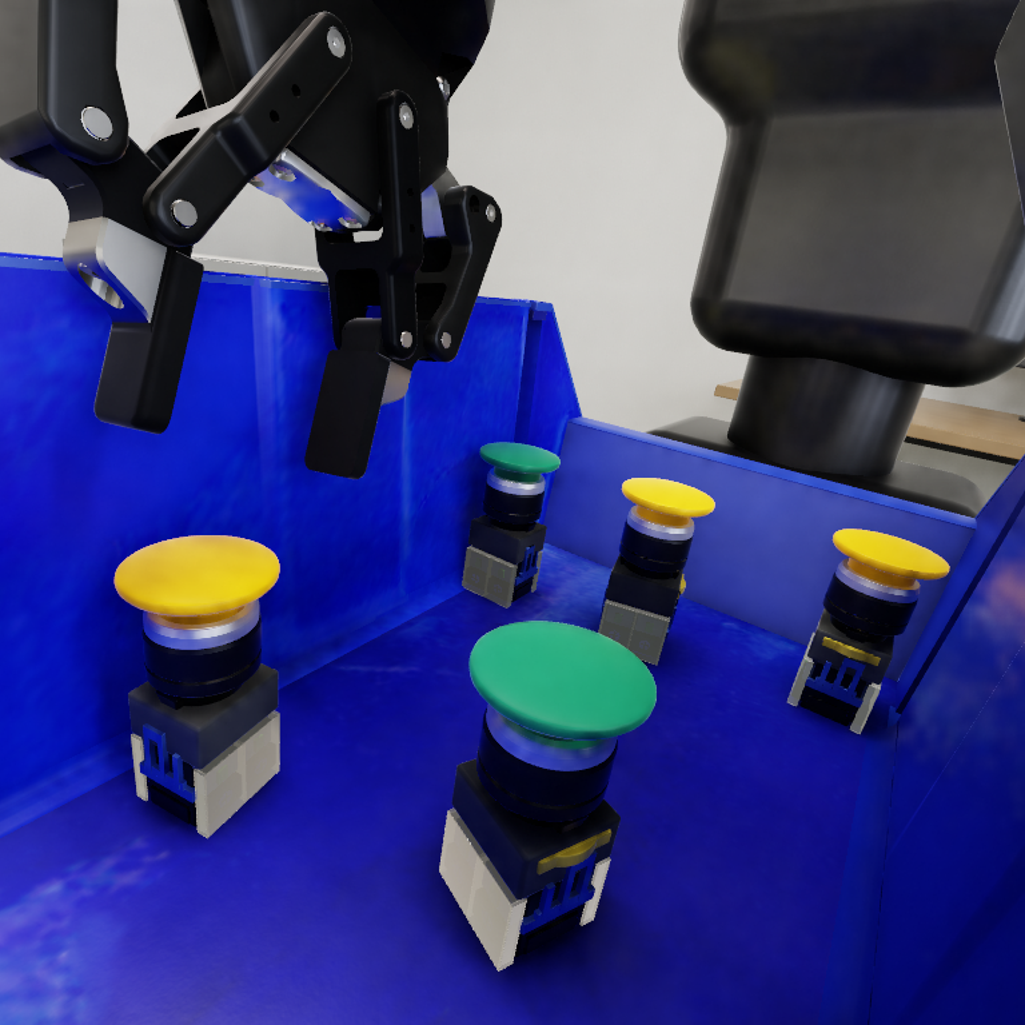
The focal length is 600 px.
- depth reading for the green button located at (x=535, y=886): 138 millimetres.
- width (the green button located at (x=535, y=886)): 40 millimetres.
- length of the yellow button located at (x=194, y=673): 81 millimetres.
